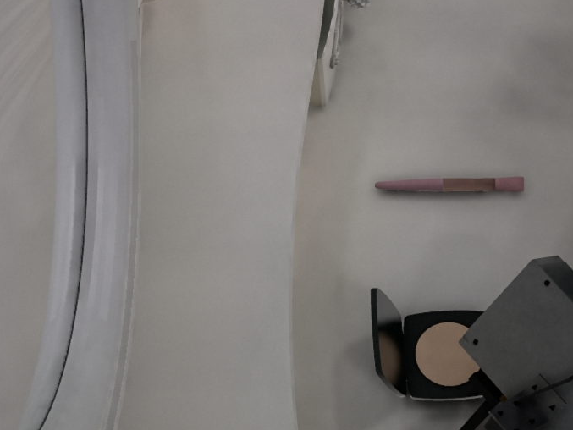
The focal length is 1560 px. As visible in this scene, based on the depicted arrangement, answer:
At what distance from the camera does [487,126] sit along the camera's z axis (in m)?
1.274

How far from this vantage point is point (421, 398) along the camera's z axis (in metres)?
1.167

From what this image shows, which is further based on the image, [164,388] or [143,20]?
[143,20]

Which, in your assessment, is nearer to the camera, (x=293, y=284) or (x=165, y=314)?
(x=165, y=314)

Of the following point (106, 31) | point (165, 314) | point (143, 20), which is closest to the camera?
point (106, 31)

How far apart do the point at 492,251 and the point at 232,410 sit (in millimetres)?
266

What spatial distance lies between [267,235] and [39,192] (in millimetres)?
272

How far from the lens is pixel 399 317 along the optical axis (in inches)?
46.69

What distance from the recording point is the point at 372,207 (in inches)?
49.18

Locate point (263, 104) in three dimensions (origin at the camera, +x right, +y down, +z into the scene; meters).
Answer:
(-0.017, -0.084, 1.187)

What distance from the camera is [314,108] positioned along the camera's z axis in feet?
4.231

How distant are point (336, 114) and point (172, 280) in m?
0.238

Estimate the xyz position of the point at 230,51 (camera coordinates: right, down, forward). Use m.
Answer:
(-0.043, -0.127, 1.208)

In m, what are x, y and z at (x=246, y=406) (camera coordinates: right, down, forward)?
(-0.028, 0.134, 1.088)

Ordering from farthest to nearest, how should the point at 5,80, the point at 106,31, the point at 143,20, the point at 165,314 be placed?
the point at 143,20 → the point at 165,314 → the point at 106,31 → the point at 5,80

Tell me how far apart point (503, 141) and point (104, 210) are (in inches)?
14.72

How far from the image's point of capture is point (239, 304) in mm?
1120

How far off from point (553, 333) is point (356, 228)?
0.244 meters

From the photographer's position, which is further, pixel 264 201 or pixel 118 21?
pixel 264 201

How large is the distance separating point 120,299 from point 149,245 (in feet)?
0.368

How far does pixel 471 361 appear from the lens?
117.6cm

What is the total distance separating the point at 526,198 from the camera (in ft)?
4.084

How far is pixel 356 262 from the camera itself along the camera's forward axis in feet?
4.036
